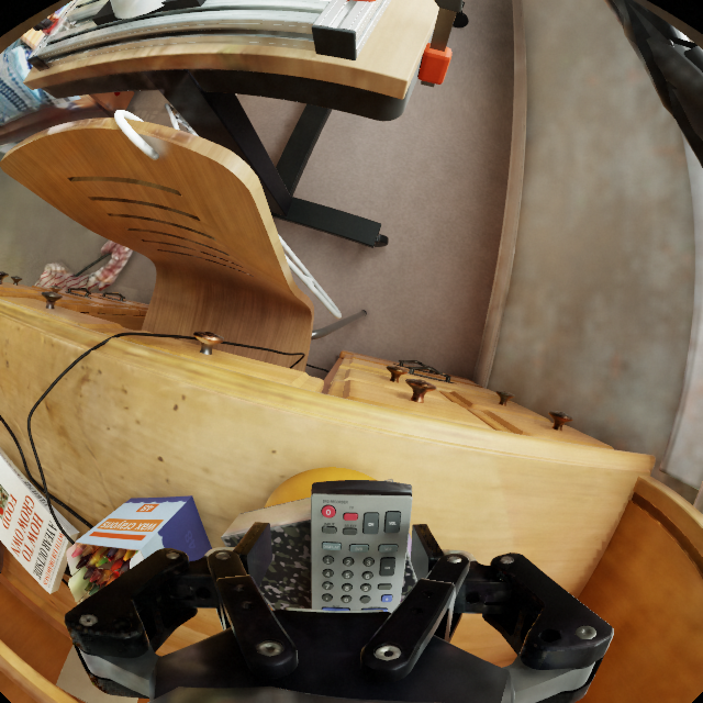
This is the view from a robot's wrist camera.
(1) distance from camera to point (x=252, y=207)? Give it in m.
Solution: Close to 0.202 m.
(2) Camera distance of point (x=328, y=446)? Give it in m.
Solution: Roughly 0.237 m.
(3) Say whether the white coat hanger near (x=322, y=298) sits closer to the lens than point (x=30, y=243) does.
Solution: Yes.
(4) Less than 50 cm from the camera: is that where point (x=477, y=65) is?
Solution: No.
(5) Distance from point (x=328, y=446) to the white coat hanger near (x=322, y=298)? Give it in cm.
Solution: About 17.9 cm, straight-line.
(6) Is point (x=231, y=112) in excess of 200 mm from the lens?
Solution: Yes.
